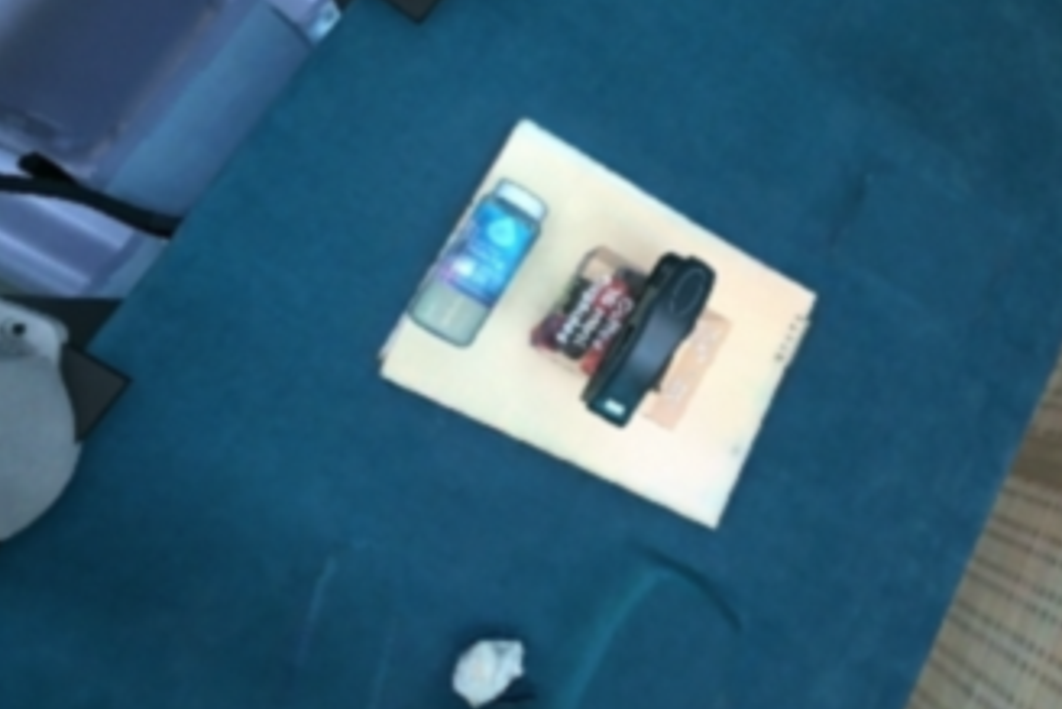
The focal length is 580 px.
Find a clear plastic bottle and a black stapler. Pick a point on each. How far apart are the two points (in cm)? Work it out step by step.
Clear plastic bottle: pixel (471, 292), depth ≈ 40.0 cm
Black stapler: pixel (681, 283), depth ≈ 36.1 cm
Difference in the image plane ≈ 14.0 cm
Depth difference = 40.0 − 36.1 = 3.9 cm
Straight-line distance = √(difference in the image plane² + depth difference²) = √(14.0² + 3.9²) = 14.5 cm
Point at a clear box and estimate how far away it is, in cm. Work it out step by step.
Location: (574, 312)
Edge pixels: (556, 362), (619, 255)
Size in pixels = √((619 − 556)² + (362 − 255)²) = 124 px
Physical size ≈ 8.5 cm
Distance = focal length × physical size / size in pixels = 580 × 8.5 / 124 = 39.8 cm
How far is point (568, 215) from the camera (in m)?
0.469
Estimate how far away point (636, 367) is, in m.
0.357
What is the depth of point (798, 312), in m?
0.506
